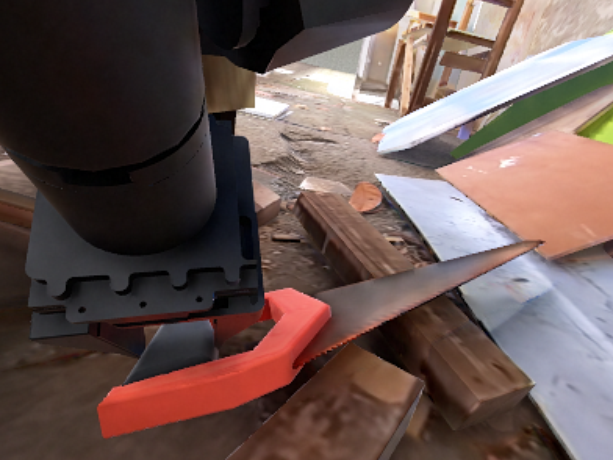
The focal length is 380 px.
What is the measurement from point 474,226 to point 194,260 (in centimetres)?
53.1

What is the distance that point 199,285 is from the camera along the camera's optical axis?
0.16m

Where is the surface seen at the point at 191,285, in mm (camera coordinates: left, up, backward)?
(45, -22, -156)

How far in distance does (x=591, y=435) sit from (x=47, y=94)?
342 millimetres

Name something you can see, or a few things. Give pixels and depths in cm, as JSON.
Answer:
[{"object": "orange board", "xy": [591, 179], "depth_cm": 60.1}, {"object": "brown beam", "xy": [365, 410], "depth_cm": 21.0}, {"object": "hand saw", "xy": [183, 371], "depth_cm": 19.2}, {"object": "blue board", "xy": [527, 91], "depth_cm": 88.8}]

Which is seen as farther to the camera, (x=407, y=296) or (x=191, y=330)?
(x=407, y=296)

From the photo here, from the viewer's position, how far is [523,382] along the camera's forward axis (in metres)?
0.26

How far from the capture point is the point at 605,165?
625mm

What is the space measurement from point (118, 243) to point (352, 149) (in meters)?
1.05

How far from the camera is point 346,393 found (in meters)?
0.22

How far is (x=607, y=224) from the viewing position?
19.02 inches

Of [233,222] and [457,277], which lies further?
[457,277]

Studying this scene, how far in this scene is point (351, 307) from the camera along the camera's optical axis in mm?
281

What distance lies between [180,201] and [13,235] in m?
0.40

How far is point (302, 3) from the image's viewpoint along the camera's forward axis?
0.322 feet

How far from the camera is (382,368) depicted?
0.24m

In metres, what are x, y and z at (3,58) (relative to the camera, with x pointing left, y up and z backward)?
(0.052, 0.029, -0.073)

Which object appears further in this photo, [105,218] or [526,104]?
[526,104]
